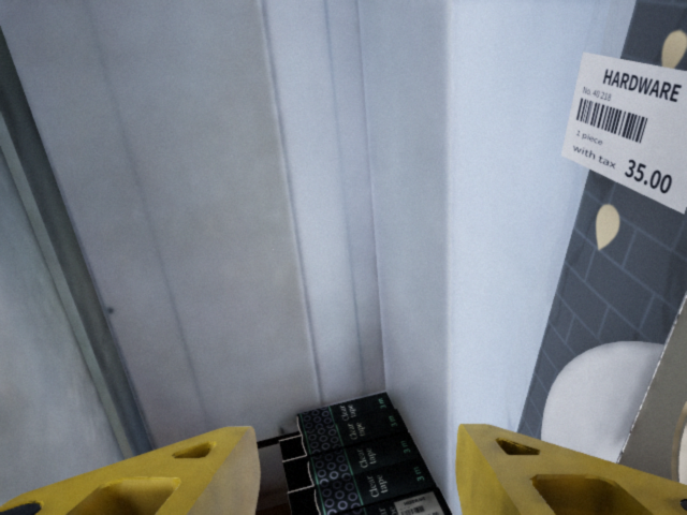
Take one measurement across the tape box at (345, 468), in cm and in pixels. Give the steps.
Physical span ≈ 15.2 cm
Edge pixels: (288, 500), (409, 433)
Span in the image = √((409 - 288)² + (500 - 433)²) = 138 px
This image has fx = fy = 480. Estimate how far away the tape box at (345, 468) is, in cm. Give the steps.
Depth = focal length · physical span / span in the image = 480 · 15.2 / 138 = 52.9 cm
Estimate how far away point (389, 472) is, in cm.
50.4
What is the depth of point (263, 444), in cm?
62.2
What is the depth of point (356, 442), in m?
0.548
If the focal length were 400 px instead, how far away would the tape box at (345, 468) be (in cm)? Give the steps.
Depth = focal length · physical span / span in the image = 400 · 15.2 / 138 = 44.1 cm
